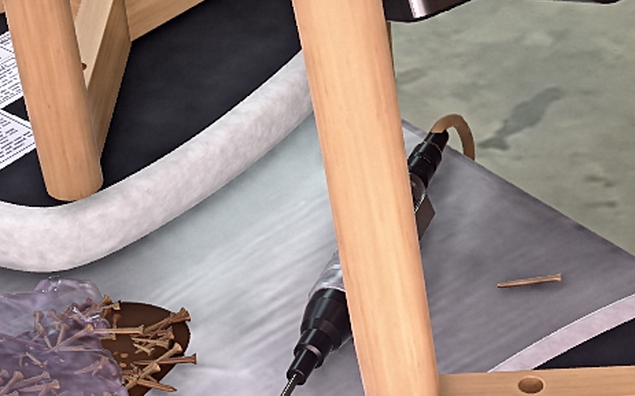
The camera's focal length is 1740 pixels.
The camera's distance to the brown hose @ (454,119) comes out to 130 centimetres.
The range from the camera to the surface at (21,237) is 116 centimetres.
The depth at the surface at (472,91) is 273 centimetres.
